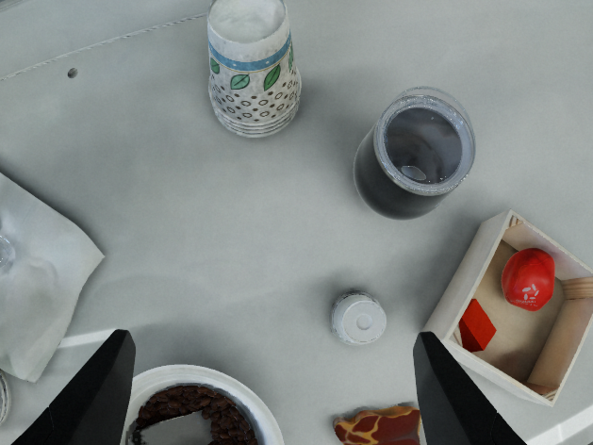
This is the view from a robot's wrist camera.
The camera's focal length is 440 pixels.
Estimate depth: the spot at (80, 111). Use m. The distance between the lens and the spot at (80, 111) is 0.432 m.
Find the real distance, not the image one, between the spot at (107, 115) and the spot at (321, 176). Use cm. From the spot at (107, 115) to the spot at (321, 176) it is 23.7 cm.
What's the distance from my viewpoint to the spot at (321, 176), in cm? From the lens, the spot at (321, 176) is about 42.6 cm away.
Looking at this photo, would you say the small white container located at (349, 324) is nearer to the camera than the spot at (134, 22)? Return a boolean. True
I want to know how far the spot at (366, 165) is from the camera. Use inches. The estimated depth of the spot at (366, 165) from the camera is 13.5 in.
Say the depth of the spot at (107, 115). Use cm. The spot at (107, 115) sits 43.2 cm from the camera.
